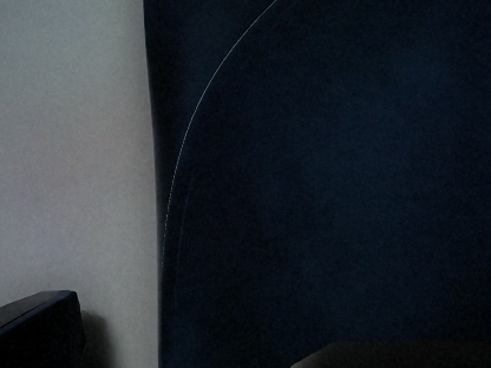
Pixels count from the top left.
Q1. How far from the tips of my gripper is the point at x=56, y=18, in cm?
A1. 8.0

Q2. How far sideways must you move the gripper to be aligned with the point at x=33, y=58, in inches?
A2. left by 2.4

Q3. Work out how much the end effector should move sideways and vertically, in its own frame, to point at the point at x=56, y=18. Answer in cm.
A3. left by 5.7, up by 5.1

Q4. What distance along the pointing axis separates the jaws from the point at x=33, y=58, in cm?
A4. 2.0

